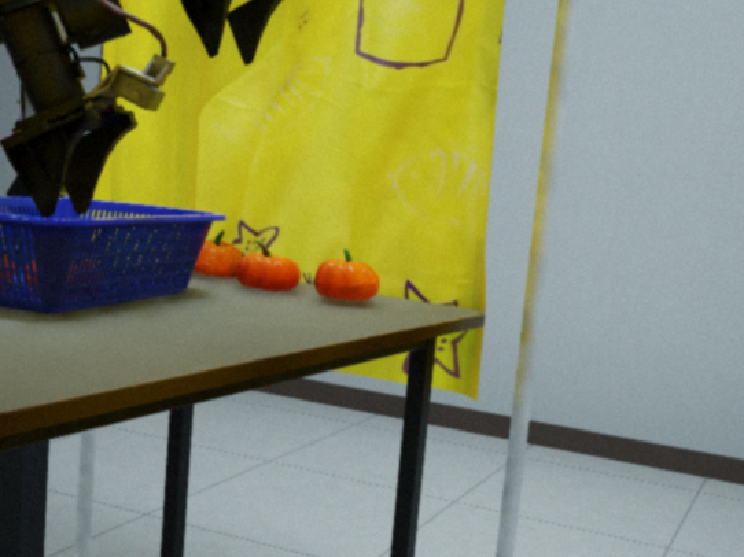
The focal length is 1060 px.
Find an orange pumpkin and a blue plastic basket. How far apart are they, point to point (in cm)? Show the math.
Orange pumpkin: pixel (275, 272), depth ~ 137.1 cm
Blue plastic basket: pixel (54, 249), depth ~ 102.3 cm
Offset in the image plane ~ 16.1 cm
Depth offset = 137.1 - 102.3 = 34.8 cm
Total distance = sqrt(offset in the image plane**2 + depth offset**2) = sqrt(16.1**2 + 34.8**2) = 38.3 cm
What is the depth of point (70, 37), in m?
1.099
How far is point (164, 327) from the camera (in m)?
1.043
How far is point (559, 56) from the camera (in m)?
1.371
